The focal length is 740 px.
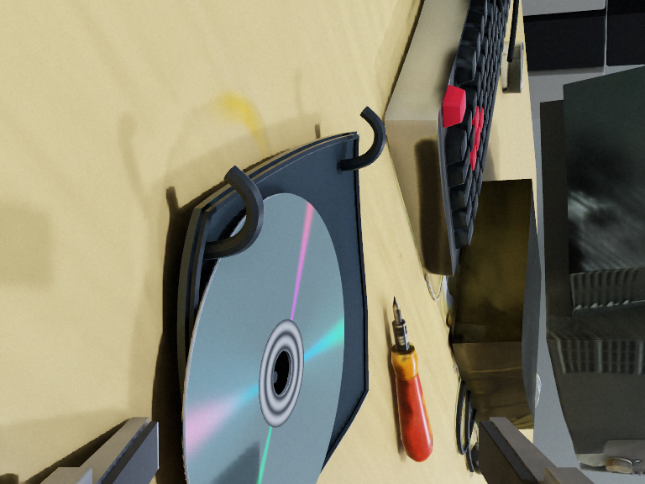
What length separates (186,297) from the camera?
0.197 m

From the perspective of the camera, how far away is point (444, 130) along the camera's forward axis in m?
0.410

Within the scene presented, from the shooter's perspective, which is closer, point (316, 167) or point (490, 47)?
point (316, 167)

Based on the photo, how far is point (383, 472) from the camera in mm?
411

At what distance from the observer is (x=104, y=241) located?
0.177m

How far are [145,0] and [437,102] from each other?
0.225 meters

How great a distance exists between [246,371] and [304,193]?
0.262ft

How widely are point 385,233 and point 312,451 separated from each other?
6.23 inches

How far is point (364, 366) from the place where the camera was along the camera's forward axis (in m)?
0.339

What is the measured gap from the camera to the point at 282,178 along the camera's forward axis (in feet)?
0.830

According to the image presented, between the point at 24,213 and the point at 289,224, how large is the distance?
0.106m

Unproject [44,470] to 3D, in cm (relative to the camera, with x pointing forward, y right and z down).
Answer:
(16.0, -6.1, 5.0)

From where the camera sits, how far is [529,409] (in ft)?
2.197

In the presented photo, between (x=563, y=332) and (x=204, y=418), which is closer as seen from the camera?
(x=204, y=418)

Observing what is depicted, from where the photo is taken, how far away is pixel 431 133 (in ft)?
1.271

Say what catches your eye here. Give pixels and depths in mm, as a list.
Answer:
- black power cord [459,406]: 609 mm
- orange bit screwdriver [411,415]: 424 mm
- black keyboard [431,78]: 402 mm

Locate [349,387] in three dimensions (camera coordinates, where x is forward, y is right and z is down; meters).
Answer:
(0.326, 0.012, 0.065)
